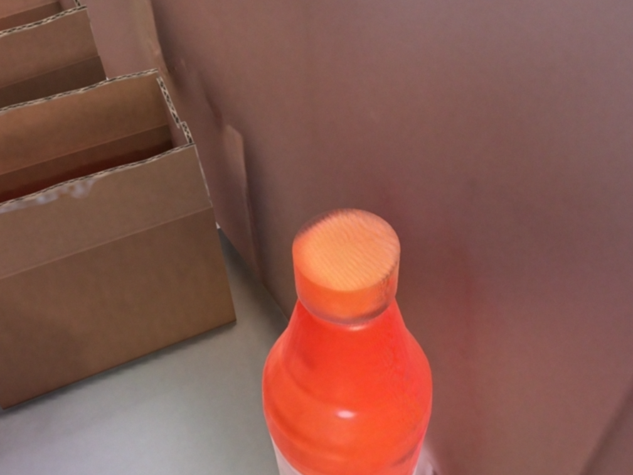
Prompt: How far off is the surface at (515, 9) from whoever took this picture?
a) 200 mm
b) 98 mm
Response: a) 200 mm

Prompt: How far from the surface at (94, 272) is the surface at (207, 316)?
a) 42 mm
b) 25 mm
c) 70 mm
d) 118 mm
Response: d) 118 mm

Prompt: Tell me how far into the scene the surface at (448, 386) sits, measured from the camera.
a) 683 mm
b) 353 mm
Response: b) 353 mm

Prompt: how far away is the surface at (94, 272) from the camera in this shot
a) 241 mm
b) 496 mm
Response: b) 496 mm

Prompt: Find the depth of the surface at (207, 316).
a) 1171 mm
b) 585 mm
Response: b) 585 mm

